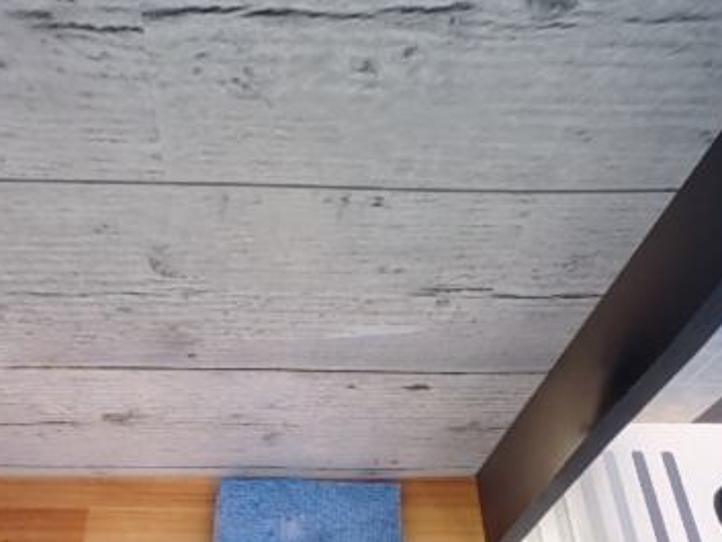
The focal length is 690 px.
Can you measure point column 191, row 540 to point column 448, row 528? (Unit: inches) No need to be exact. The 3D distance between point column 191, row 540 and point column 448, row 528 comes to 6 inches.
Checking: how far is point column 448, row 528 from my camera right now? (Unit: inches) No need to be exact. The scene depth at point column 448, row 528 is 15 inches.
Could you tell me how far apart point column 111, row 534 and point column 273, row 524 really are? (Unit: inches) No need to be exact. The real-world distance between point column 111, row 534 and point column 273, row 524 is approximately 3 inches.
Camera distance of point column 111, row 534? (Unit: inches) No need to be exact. The z-distance from the camera to point column 111, row 534 is 14 inches.
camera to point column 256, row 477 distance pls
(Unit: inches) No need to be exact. From the lens, point column 256, row 477 is about 15 inches away.
